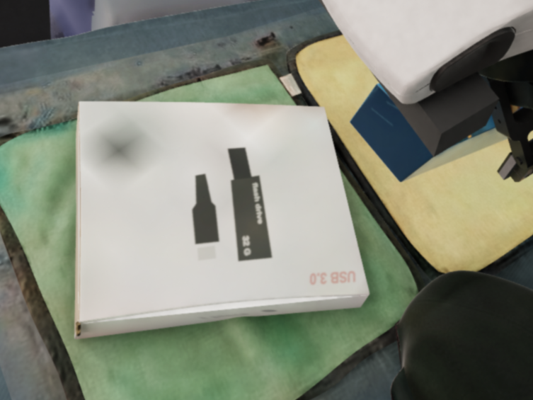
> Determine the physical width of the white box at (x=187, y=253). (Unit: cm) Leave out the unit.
20.1
